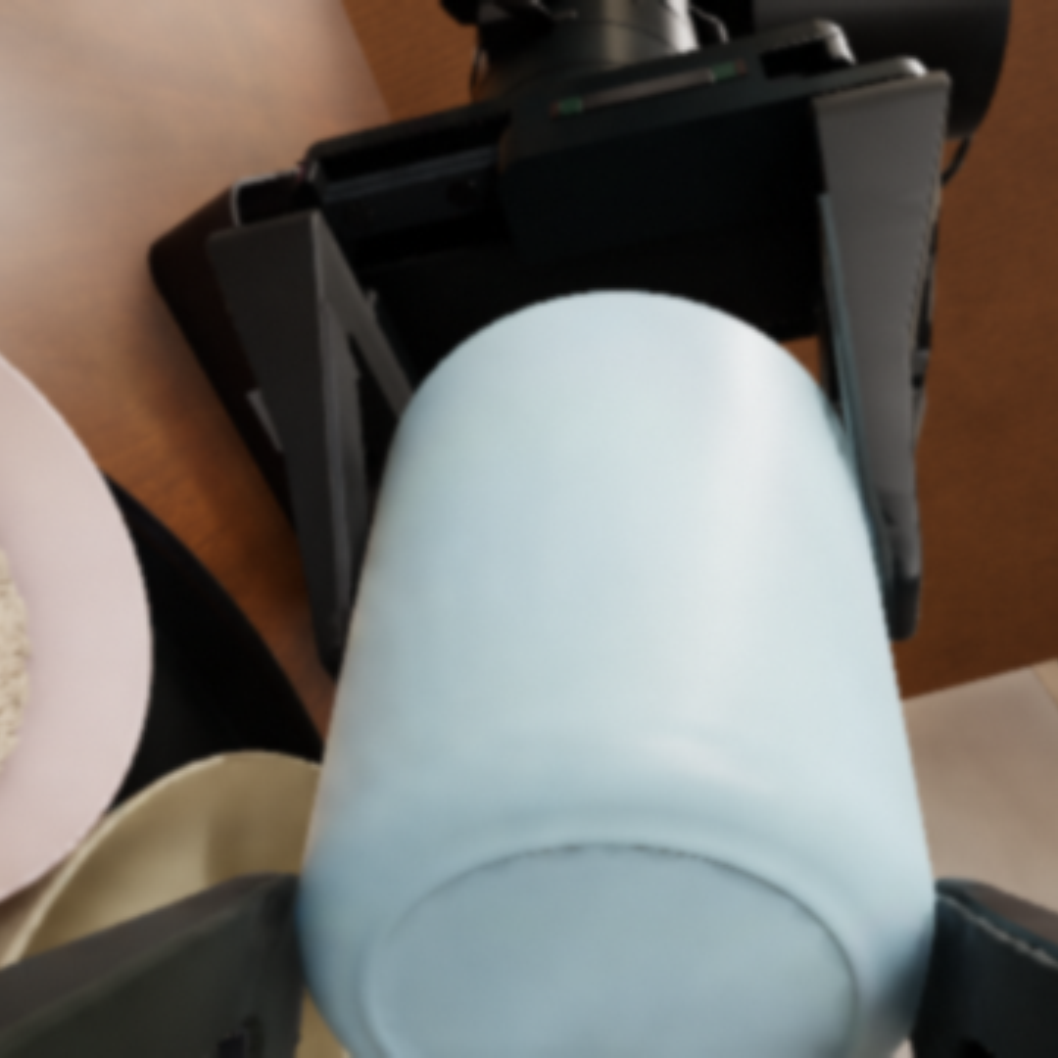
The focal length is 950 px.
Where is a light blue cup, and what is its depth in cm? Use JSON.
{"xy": [659, 683], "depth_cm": 7.4}
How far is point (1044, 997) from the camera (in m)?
0.06
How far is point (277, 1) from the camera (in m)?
0.59
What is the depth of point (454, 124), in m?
0.17
